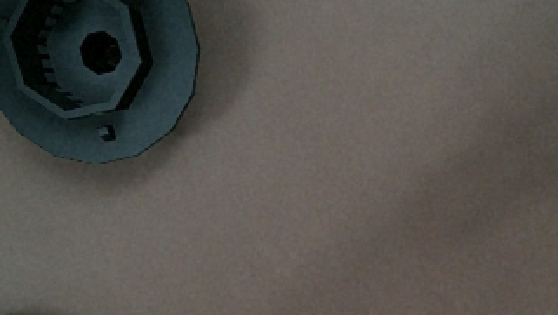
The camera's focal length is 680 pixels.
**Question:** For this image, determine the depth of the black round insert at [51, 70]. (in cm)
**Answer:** Looks like 27.1 cm.

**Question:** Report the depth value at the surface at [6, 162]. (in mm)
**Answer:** Roughly 298 mm.

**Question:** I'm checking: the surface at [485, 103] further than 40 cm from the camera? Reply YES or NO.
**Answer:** NO

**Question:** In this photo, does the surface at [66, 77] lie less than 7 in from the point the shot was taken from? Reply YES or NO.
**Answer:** NO

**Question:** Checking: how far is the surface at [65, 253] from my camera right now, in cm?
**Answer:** The depth is 29.8 cm.

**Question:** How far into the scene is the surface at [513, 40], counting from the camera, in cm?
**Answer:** It's roughly 26.1 cm from the lens.

